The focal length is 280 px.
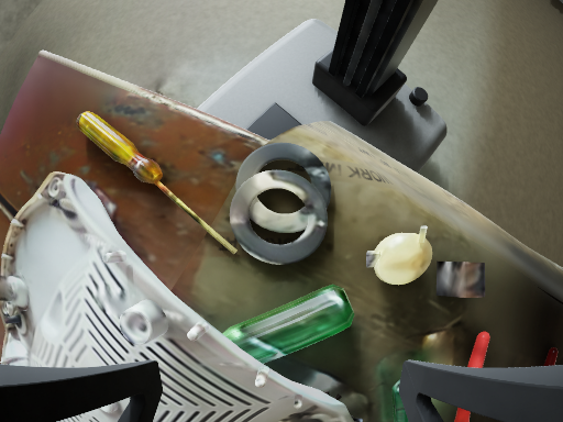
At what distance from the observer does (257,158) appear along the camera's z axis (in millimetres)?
197

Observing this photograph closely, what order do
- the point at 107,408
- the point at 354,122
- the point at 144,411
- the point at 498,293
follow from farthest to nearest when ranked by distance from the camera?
the point at 354,122
the point at 498,293
the point at 107,408
the point at 144,411

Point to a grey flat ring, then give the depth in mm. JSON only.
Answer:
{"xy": [312, 211], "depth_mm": 190}

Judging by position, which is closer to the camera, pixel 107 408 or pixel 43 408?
pixel 43 408

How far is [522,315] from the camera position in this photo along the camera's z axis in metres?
0.185

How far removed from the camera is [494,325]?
185 mm

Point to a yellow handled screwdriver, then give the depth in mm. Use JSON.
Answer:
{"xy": [107, 136], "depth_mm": 193}

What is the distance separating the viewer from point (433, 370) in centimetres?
6.5

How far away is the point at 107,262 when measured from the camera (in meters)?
0.116

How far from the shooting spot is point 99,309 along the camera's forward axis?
0.140 m

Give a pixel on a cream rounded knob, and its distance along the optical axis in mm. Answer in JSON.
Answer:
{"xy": [411, 257], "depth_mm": 158}

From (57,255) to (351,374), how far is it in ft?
0.782

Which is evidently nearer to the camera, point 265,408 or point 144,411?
point 144,411

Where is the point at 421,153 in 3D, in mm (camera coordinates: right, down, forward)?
(311, -128, 569)

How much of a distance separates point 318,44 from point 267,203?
57.5cm

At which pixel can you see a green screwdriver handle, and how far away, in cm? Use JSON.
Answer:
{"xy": [272, 340], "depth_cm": 15.7}

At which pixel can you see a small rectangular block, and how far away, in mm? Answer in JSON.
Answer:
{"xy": [451, 285], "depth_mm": 169}

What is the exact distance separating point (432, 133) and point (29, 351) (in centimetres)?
77.6

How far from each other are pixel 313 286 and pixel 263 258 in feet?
0.134

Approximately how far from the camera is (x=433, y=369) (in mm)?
65

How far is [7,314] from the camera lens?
174 millimetres

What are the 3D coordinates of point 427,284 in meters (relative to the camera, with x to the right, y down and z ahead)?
(0.111, 0.055, 0.191)

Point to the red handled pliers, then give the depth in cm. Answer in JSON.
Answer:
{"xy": [475, 358], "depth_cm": 17.0}
